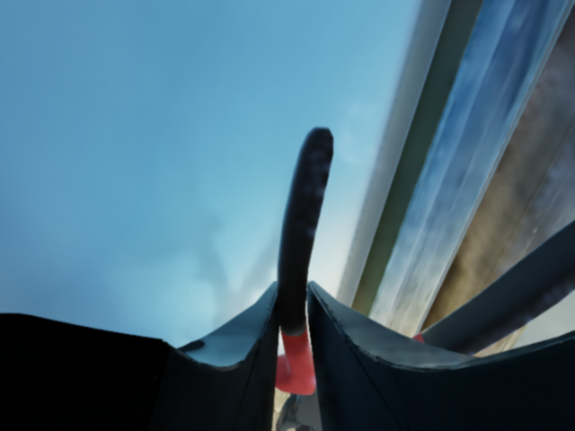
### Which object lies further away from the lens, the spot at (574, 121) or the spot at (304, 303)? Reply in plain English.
Between the spot at (304, 303) and the spot at (574, 121), the one that lies farther from the camera is the spot at (574, 121).

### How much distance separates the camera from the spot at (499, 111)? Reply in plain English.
Relative to the camera, the spot at (499, 111) sits at a depth of 0.161 m.

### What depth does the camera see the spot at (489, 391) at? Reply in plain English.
The depth at the spot at (489, 391) is 0.017 m.

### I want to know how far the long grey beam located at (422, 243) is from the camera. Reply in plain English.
The long grey beam located at (422, 243) appears at a camera distance of 0.193 m.

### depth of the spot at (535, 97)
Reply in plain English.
Judging by eye, the spot at (535, 97) is 0.187 m from the camera.

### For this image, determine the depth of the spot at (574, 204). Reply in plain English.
Looking through the camera, the spot at (574, 204) is about 0.193 m away.

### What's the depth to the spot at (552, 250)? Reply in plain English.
The spot at (552, 250) has a depth from the camera of 0.089 m.

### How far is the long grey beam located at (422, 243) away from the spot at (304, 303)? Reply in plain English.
Between the long grey beam located at (422, 243) and the spot at (304, 303), the distance is 0.139 m.

